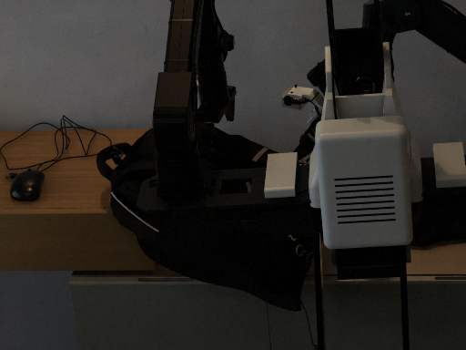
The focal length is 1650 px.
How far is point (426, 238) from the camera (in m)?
3.48
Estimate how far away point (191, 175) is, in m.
2.97
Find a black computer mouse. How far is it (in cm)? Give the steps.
Location: (33, 183)
Edge pixels: (10, 185), (43, 185)
Size in the image = 43 − 10 = 33 px
Actual size ≈ 6.8 cm
Distance from the camera = focal length × actual size ÷ size in the image = 1650 × 6.8 ÷ 33 = 340.0 cm
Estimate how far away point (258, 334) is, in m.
3.50
